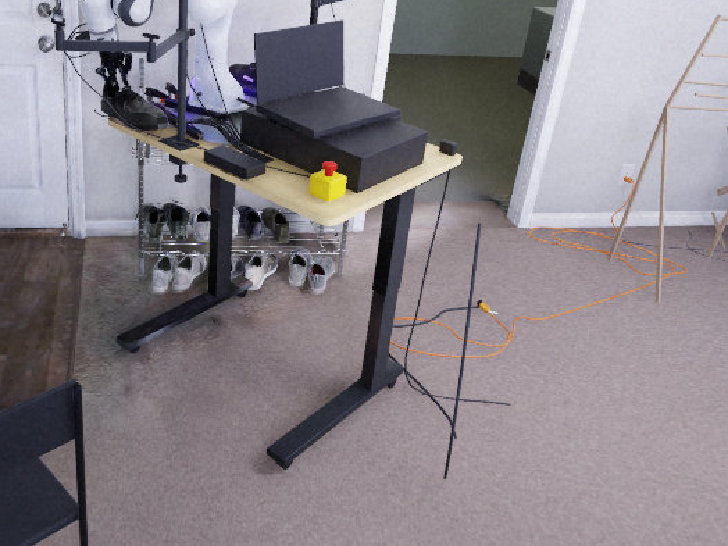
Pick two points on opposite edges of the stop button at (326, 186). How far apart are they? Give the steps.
Actual span: about 10.8 cm
Opposite edges: (325, 201), (330, 161)
Span in pixels = sqrt((330 - 325)^2 + (201 - 161)^2) = 40 px
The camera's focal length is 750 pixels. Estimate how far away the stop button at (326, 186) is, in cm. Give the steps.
Distance = focal length * actual span / span in pixels = 750 * 10.8 / 40 = 202.5 cm
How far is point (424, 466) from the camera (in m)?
2.448
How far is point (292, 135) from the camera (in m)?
2.186
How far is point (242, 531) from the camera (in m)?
2.163
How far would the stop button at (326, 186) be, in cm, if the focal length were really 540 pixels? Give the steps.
Distance = focal length * actual span / span in pixels = 540 * 10.8 / 40 = 145.8 cm
